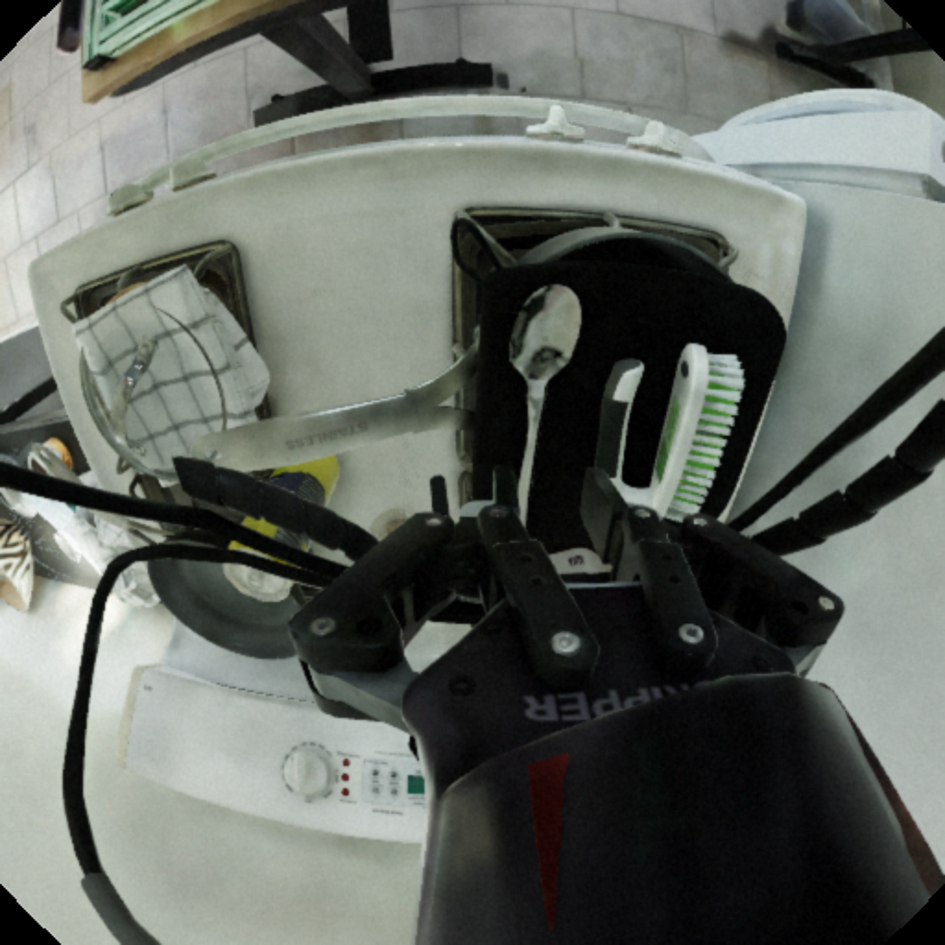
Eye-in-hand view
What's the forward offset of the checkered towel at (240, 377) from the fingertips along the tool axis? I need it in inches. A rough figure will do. 5 inches.
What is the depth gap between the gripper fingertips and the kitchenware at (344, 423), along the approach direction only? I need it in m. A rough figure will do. 0.05 meters.
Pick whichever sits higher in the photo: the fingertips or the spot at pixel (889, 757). The fingertips.
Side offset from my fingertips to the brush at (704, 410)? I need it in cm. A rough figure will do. Right: 9 centimeters.
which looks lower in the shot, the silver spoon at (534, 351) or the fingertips The fingertips.
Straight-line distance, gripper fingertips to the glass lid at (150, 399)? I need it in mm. 308 millimeters.
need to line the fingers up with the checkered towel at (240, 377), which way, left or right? Left.
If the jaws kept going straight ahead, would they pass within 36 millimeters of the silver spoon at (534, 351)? No.
